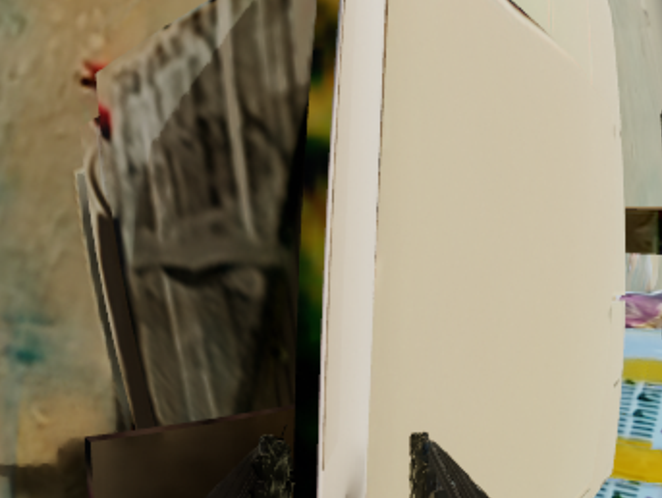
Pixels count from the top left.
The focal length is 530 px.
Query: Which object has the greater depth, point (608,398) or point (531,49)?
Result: Point (608,398).
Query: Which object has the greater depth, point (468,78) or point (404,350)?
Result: Point (468,78).
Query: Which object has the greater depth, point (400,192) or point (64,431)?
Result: Point (64,431).
